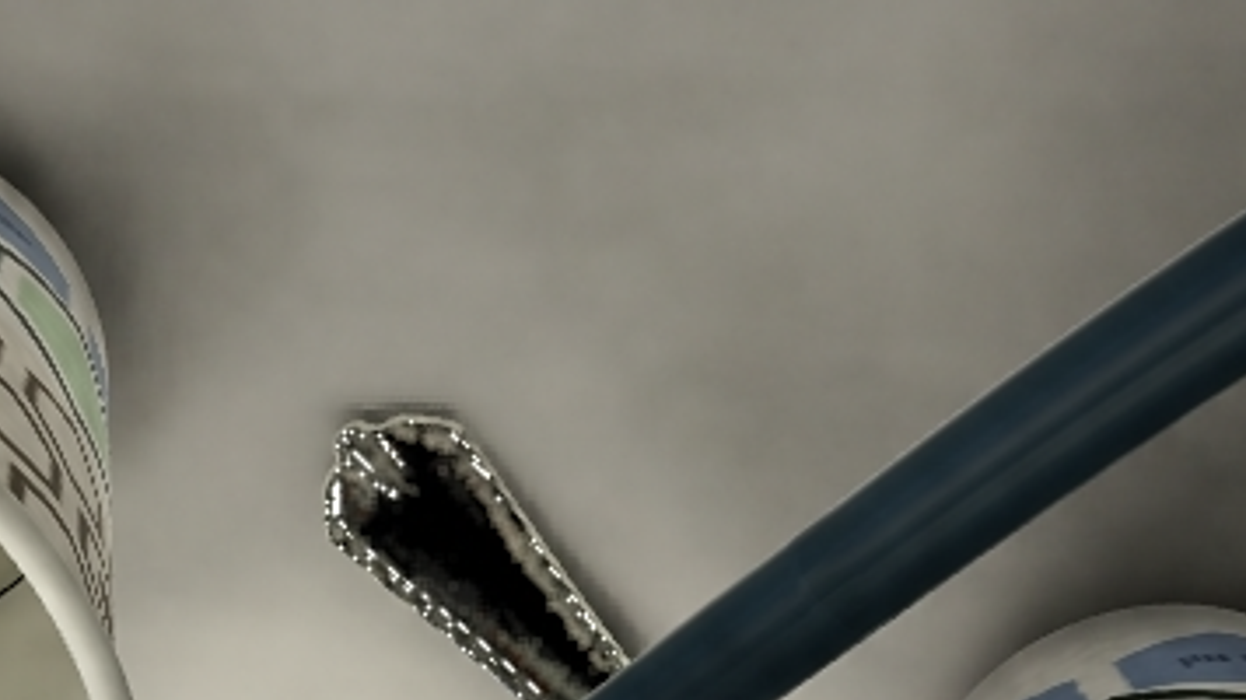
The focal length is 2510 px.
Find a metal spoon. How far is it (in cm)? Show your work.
Position in the image: (547, 656)
Endpoints: (407, 605), (524, 517)
Apparent size = sqrt((524 - 407)^2 + (605 - 517)^2) = 146 px
True size: about 1.8 cm
Distance = focal length * true size / apparent size = 2510 * 1.8 / 146 = 30.9 cm
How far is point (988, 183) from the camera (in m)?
0.289
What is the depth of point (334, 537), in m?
0.303
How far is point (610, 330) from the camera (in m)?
0.296
